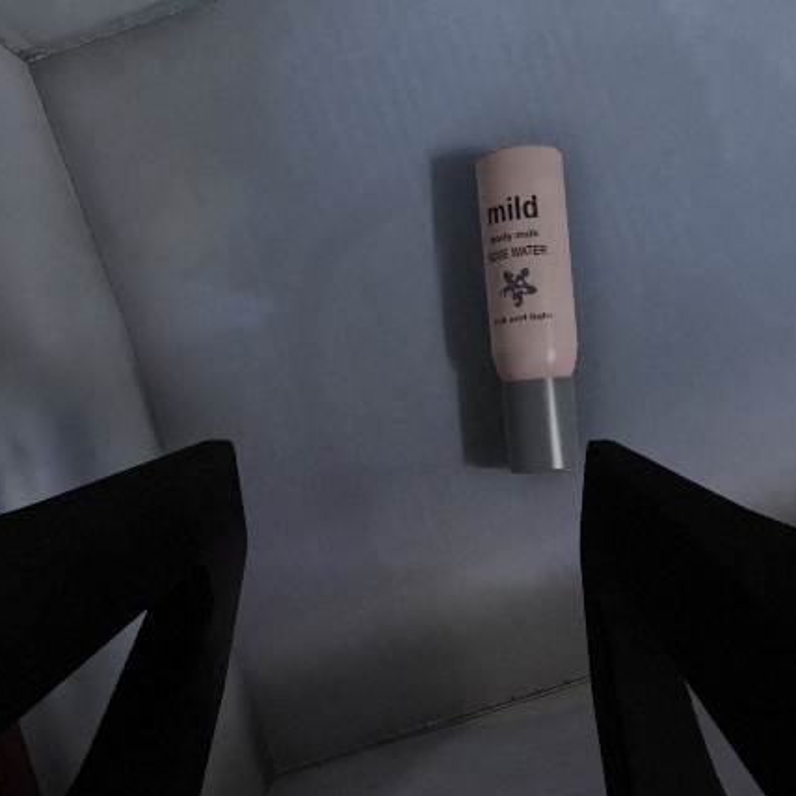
In reality, the pink lotion tube at (536,231) is 1.9 centimetres wide.
The overall length of the pink lotion tube at (536,231) works out to 5.1 centimetres.
